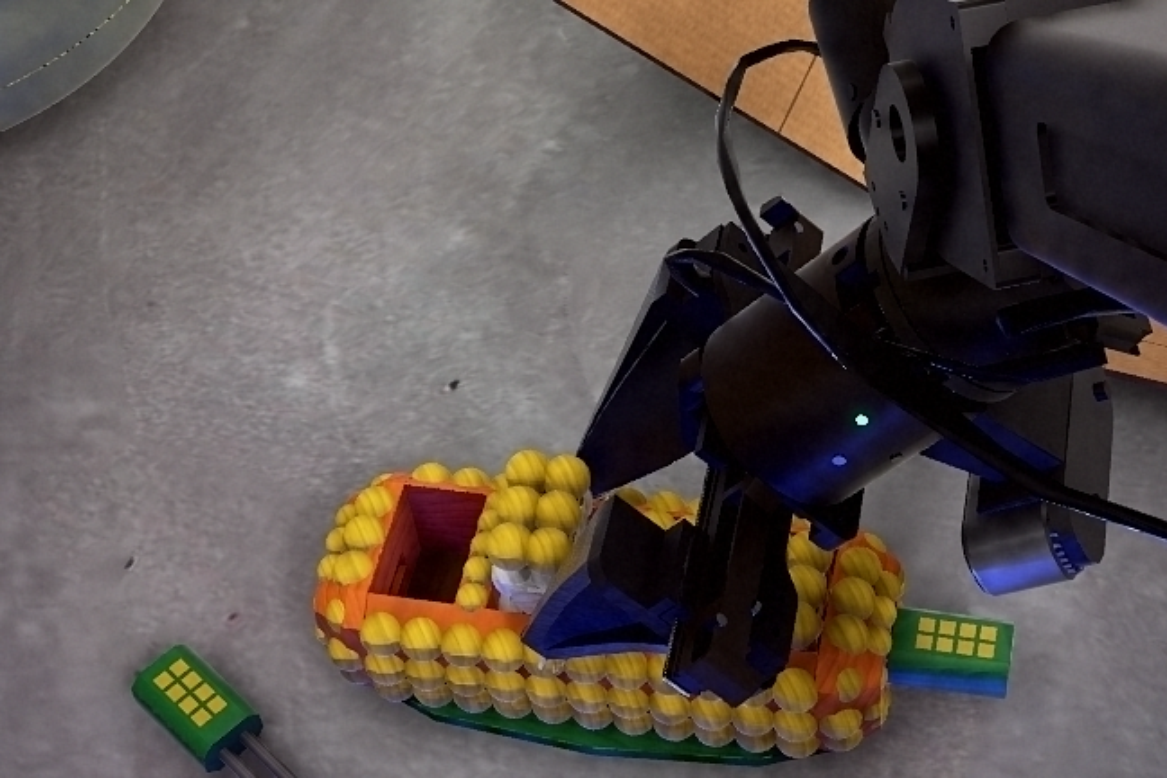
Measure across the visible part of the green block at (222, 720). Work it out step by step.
Real size: about 2.3 cm
Opposite edges: (189, 754), (244, 698)
Size in pixels = sqrt((244 - 189)^2 + (754 - 698)^2) = 78 px
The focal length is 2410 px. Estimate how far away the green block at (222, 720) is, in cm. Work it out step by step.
Distance = focal length * real size / size in pixels = 2410 * 2.3 / 78 = 71.1 cm
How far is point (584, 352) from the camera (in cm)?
82.7
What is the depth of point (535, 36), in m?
0.93
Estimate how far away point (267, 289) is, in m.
0.85
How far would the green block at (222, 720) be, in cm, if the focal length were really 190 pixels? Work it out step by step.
Distance = focal length * real size / size in pixels = 190 * 2.3 / 78 = 5.6 cm
